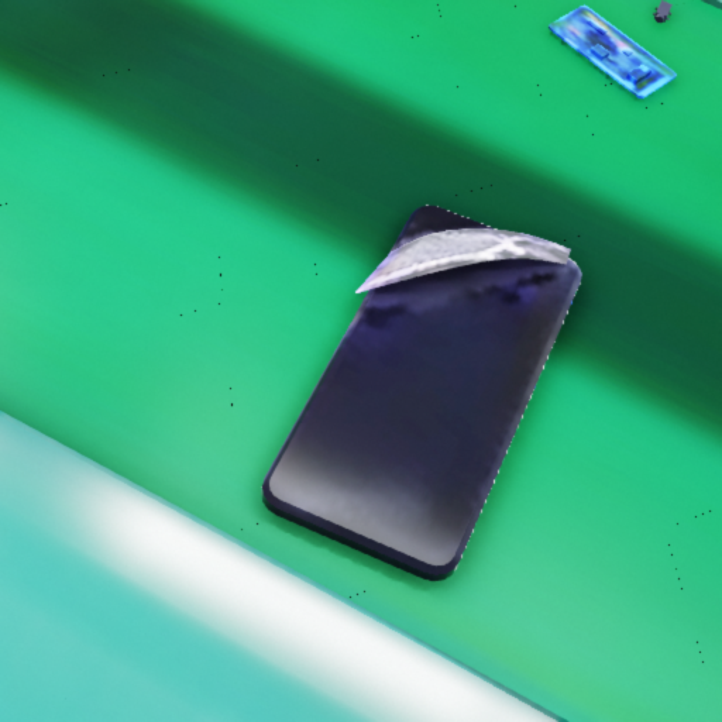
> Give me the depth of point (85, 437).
0.572 m.
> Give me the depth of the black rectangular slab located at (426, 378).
0.599 m.
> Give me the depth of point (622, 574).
0.567 m.
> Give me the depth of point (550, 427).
0.604 m.
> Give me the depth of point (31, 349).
0.594 m.
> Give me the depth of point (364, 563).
0.555 m.
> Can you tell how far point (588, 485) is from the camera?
0.590 m.
